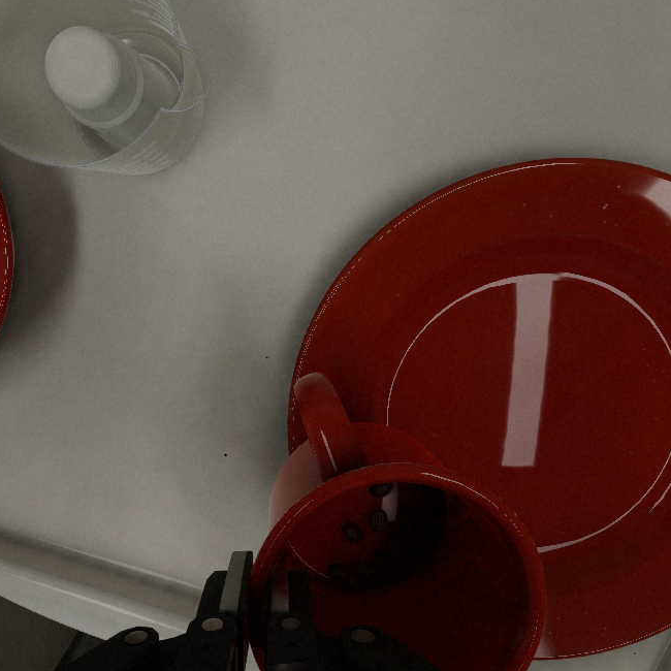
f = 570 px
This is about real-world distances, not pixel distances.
What's the distance between the spot at pixel (644, 651) and the spot at pixel (404, 518)? Answer in a sentence.
Answer: The distance is about 202 millimetres.
Not the pixel distance, the real one: how far is the spot at pixel (615, 581) from the spot at pixel (450, 314)? Tell me briefly.
Answer: Looks like 168 millimetres.
What's the depth to the spot at pixel (173, 256)? Tell me briefly.
Answer: Estimated at 290 millimetres.
which one is more distant the spot at pixel (380, 640) or the spot at pixel (450, 314)
Answer in a sentence.
Answer: I think the spot at pixel (450, 314).
What distance separates the spot at pixel (57, 506) from the spot at pixel (380, 640)? Tell me briefly.
Answer: Roughly 244 millimetres.
How much further from the camera does the spot at pixel (615, 581) appear to be than the spot at pixel (404, 518)? Tell me briefly.
Answer: Around 66 millimetres deeper.
